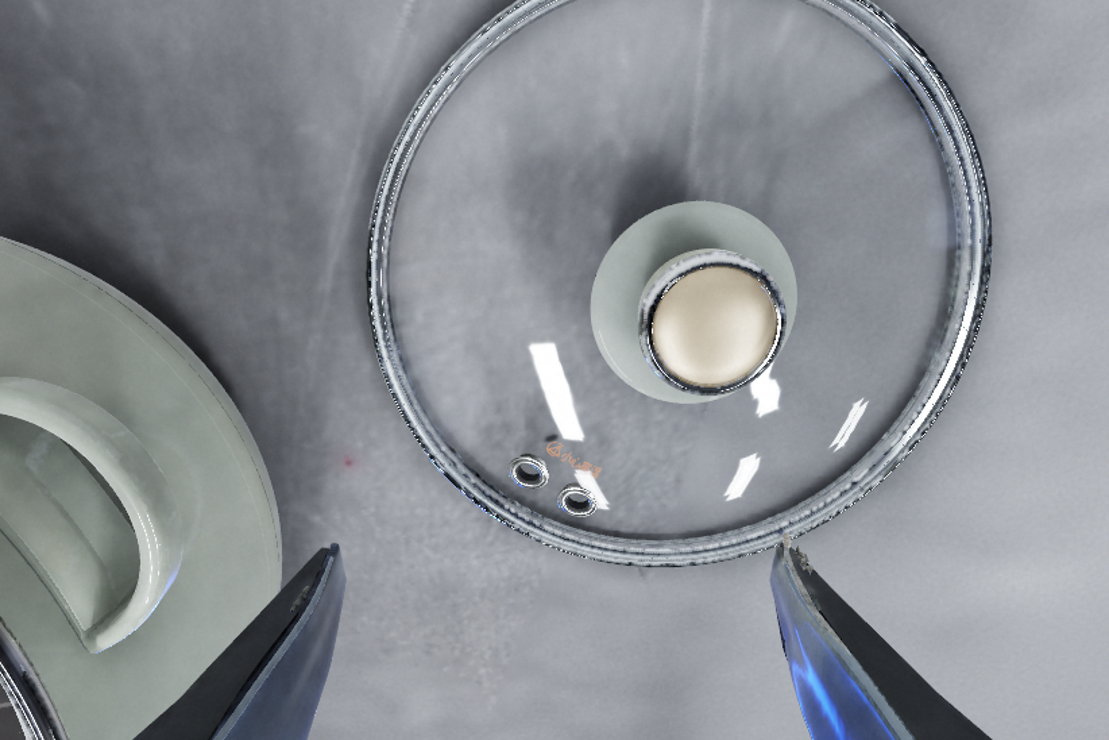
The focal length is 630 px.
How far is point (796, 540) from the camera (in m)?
0.281
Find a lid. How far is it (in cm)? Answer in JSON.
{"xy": [675, 297], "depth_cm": 18.6}
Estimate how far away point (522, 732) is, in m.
0.309
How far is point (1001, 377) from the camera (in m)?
0.261
